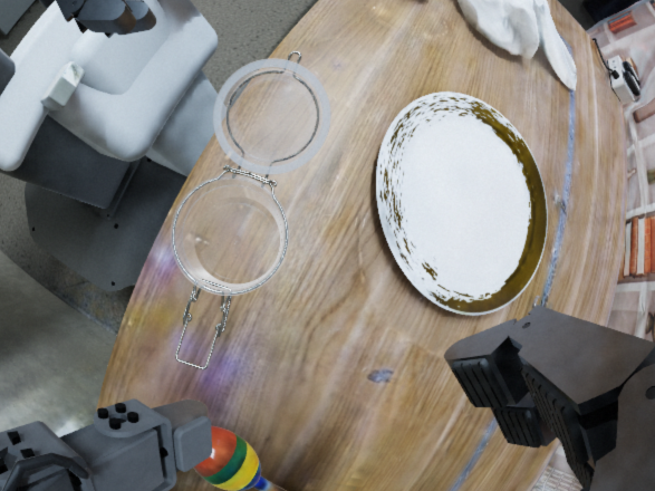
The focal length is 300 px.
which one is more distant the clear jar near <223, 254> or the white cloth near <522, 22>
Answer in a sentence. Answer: The white cloth is deeper.
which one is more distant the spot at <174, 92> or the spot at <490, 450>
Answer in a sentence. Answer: The spot at <174, 92> is deeper.
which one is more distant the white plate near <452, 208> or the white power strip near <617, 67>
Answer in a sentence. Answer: The white power strip is deeper.
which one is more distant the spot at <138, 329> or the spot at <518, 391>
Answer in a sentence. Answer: The spot at <138, 329> is deeper.
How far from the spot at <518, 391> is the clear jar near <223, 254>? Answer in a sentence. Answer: I'd say 24.1 centimetres.
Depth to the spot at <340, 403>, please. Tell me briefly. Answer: Around 28.0 centimetres.
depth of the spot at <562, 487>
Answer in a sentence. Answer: The camera is 31.5 centimetres from the spot at <562, 487>.
